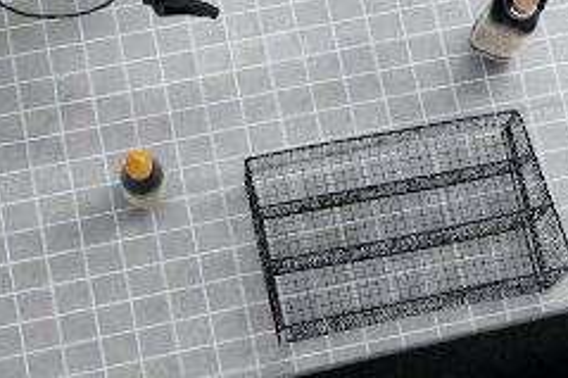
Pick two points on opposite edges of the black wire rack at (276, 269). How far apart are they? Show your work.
Real size ≈ 37.7 cm
Opposite edges: (259, 254), (548, 194)
Size in the image = √((548 - 259)² + (254 - 194)²) = 295 px
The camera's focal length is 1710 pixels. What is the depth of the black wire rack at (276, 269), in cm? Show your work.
Depth = focal length × real size / size in the image = 1710 × 37.7 / 295 = 218.5 cm
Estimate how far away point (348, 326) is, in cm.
212.9
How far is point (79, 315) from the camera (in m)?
2.188
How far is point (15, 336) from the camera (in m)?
2.174
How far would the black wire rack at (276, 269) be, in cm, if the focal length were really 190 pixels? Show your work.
Depth = focal length × real size / size in the image = 190 × 37.7 / 295 = 24.3 cm
